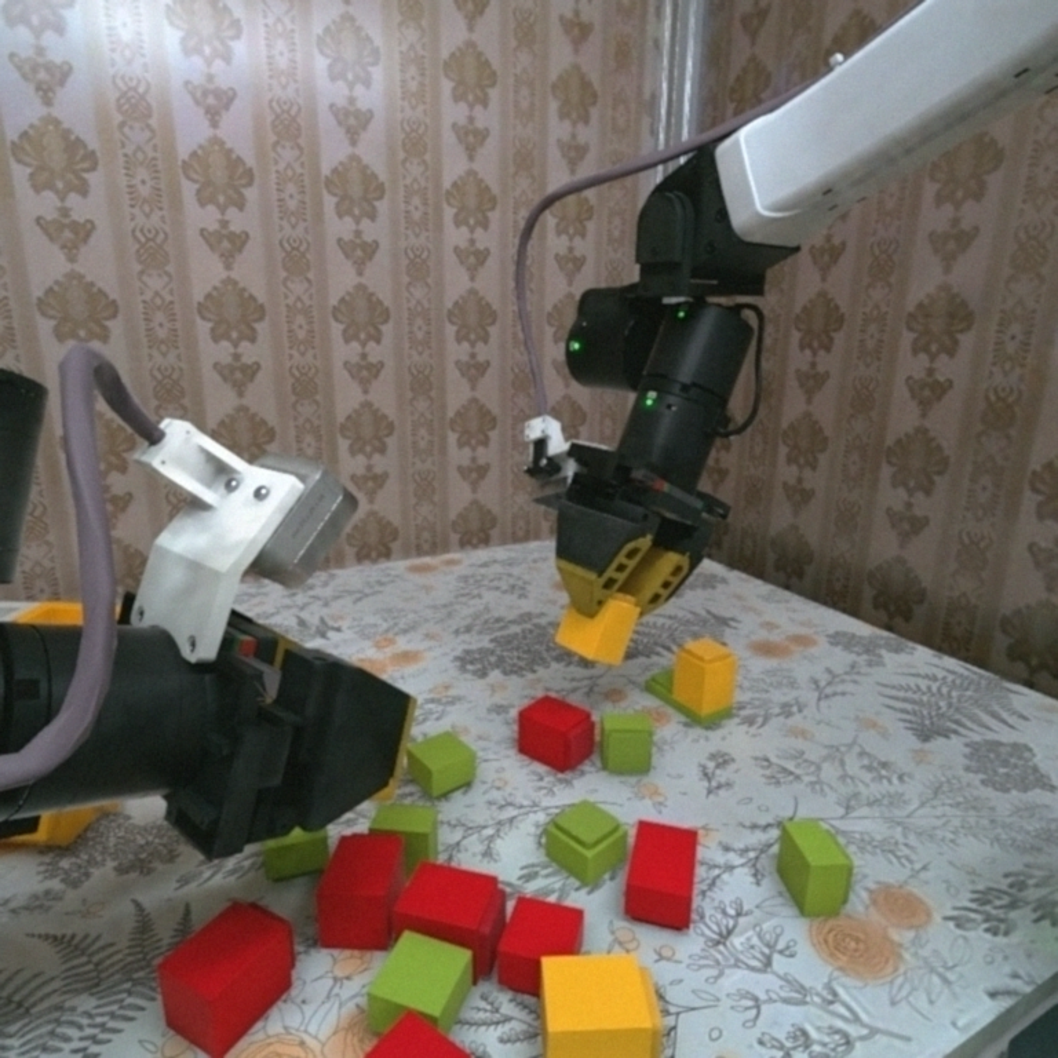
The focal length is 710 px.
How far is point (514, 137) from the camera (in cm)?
85.9
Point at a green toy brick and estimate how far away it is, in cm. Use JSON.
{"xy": [411, 971], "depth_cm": 28.7}
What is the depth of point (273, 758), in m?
0.227
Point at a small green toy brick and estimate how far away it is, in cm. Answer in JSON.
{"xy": [818, 857], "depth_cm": 34.3}
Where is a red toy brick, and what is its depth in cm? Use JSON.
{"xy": [232, 953], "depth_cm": 28.5}
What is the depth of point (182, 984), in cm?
27.3
